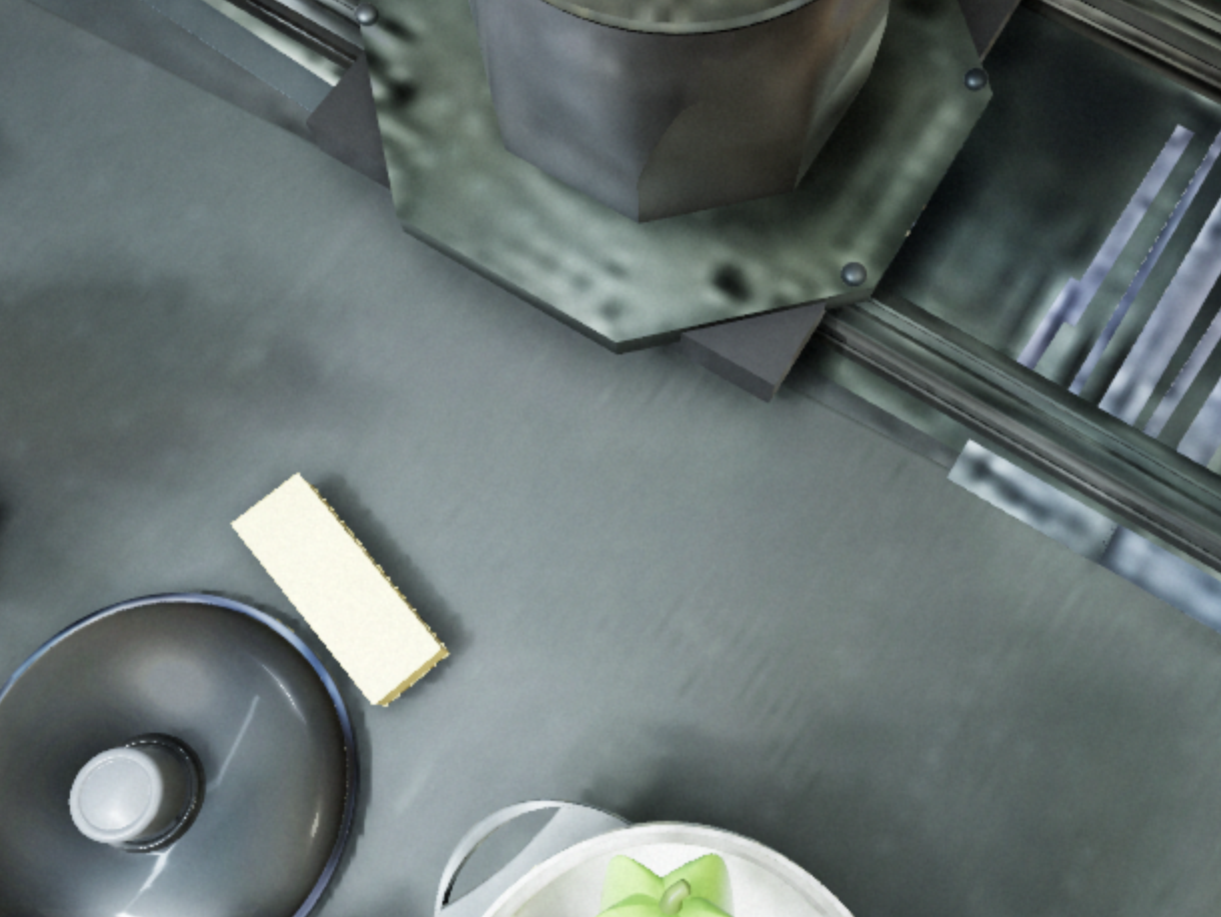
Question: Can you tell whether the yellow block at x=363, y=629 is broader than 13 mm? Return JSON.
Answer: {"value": true}

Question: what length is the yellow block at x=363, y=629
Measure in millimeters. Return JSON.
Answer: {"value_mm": 78}

